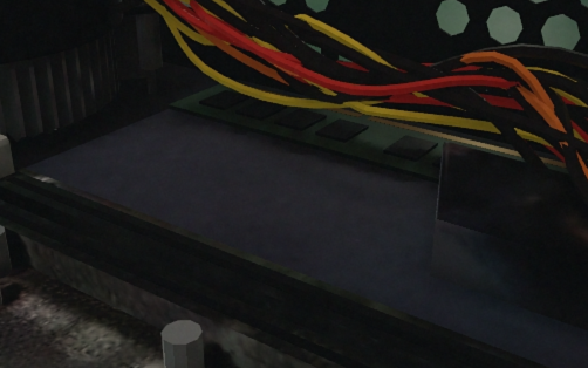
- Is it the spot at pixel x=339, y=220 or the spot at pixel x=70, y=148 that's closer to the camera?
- Of the spot at pixel x=339, y=220 and the spot at pixel x=70, y=148, the lower depth value goes to the spot at pixel x=339, y=220.
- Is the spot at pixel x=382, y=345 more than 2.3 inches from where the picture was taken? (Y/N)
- Y
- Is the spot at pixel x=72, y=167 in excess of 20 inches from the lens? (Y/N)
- N
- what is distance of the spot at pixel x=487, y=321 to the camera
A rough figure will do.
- The range from the camera to the spot at pixel x=487, y=321 is 6 inches.
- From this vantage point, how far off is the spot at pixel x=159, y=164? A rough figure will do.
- The depth at the spot at pixel x=159, y=164 is 8 inches.
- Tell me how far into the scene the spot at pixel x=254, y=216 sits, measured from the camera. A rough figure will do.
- The distance from the camera to the spot at pixel x=254, y=216 is 7 inches.
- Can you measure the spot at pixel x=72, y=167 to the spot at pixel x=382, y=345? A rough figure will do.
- The actual distance between the spot at pixel x=72, y=167 and the spot at pixel x=382, y=345 is close to 4 inches.
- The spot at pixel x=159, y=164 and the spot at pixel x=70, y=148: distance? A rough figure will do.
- The distance separating the spot at pixel x=159, y=164 and the spot at pixel x=70, y=148 is roughly 1 inch.
